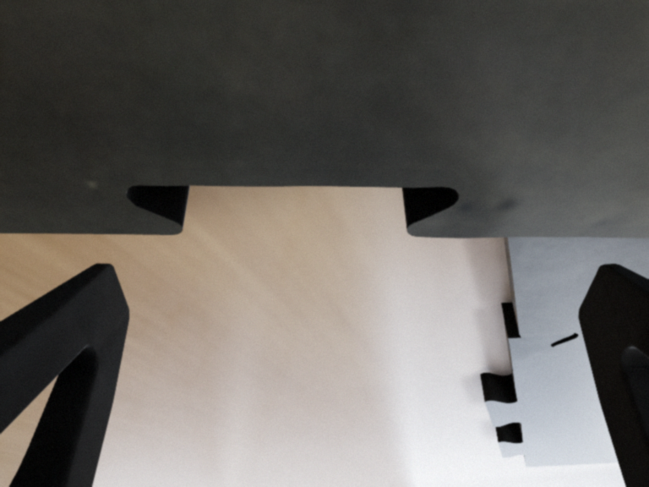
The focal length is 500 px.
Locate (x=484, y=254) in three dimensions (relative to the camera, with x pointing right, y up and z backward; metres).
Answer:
(0.061, -0.004, -0.192)

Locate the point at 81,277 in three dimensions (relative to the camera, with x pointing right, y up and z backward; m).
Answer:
(-0.041, -0.006, -0.084)

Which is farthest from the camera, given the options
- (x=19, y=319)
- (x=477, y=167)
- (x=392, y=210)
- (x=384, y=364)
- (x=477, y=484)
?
(x=477, y=484)

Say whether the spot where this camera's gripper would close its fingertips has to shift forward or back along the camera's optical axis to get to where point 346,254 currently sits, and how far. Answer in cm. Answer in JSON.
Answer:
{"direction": "forward", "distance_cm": 9.6}

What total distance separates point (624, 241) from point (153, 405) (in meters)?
0.33

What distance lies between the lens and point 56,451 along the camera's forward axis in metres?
0.08

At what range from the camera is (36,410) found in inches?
15.33

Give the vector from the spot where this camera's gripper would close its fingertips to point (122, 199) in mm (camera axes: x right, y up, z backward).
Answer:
(-49, 18, -11)

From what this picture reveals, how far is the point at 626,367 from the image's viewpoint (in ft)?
0.28

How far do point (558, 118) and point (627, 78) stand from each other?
11 mm

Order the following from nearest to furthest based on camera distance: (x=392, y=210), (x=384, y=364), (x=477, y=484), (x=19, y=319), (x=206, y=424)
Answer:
(x=19, y=319) < (x=392, y=210) < (x=384, y=364) < (x=206, y=424) < (x=477, y=484)

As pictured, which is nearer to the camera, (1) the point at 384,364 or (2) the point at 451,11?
(2) the point at 451,11

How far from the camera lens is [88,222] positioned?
11.4cm

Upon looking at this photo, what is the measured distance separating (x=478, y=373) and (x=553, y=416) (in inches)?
2.56

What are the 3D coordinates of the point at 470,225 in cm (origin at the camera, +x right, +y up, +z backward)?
(3.3, 0.4, -11.4)

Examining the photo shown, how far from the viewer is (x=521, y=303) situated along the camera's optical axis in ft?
0.61

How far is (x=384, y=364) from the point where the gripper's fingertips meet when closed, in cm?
21.1

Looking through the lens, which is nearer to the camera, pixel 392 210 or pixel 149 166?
pixel 149 166

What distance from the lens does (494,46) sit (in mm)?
75

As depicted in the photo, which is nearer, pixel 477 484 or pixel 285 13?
pixel 285 13

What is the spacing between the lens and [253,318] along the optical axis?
24.2cm

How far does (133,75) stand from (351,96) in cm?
3.5

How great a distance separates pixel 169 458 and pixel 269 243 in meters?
0.47

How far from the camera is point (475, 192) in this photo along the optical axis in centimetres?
10.4

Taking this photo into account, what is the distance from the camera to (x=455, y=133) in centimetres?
9.0

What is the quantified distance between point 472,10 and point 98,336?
7.8 cm

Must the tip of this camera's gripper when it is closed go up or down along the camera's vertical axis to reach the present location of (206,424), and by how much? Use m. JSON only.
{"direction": "down", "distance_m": 0.142}
